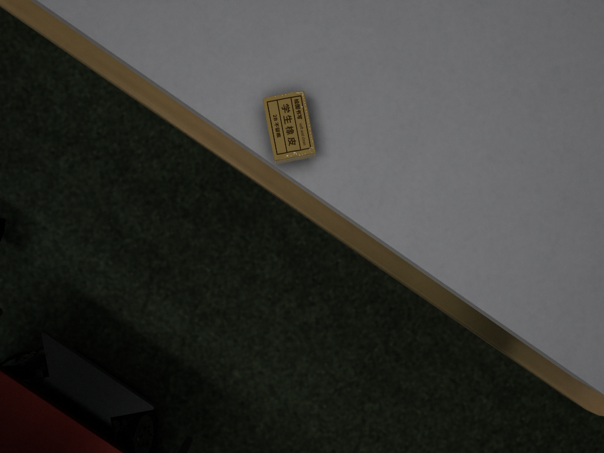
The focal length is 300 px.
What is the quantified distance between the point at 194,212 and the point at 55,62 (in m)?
0.548

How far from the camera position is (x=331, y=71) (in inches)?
6.59

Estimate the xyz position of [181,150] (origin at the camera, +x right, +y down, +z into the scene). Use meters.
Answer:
(-0.326, -0.206, 0.825)

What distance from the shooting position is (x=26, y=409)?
564 mm

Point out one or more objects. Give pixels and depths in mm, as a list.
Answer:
- tan eraser [283,128]: 156 mm

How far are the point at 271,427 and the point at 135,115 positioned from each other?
933 millimetres

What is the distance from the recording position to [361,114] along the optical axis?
0.168 m

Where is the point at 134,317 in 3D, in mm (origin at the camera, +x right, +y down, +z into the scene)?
(-459, 247, 829)

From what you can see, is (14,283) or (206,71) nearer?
(206,71)

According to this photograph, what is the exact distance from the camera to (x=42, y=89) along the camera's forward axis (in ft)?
2.679

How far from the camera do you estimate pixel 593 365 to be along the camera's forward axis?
0.172 metres

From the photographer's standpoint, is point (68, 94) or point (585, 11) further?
point (68, 94)

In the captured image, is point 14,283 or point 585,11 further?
point 14,283

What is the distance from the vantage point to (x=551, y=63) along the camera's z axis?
0.555ft

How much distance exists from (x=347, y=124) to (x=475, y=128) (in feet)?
0.234

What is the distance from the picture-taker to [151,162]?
0.824m

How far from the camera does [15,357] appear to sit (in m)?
0.762

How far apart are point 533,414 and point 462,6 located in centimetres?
109.8
